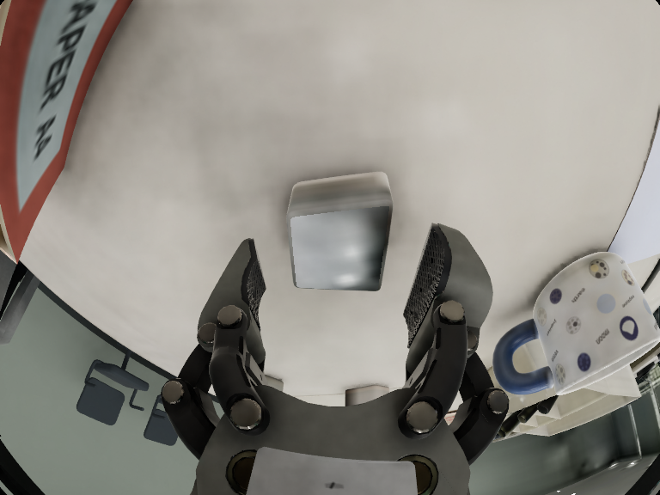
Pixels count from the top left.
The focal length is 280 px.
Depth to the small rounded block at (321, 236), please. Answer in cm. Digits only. 11.6
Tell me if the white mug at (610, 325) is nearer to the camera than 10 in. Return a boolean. true
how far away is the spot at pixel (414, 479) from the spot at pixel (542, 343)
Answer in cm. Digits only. 19.0
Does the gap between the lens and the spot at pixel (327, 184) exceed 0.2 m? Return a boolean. false
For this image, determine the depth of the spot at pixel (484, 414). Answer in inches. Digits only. 2.6
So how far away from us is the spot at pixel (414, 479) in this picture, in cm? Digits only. 4.9
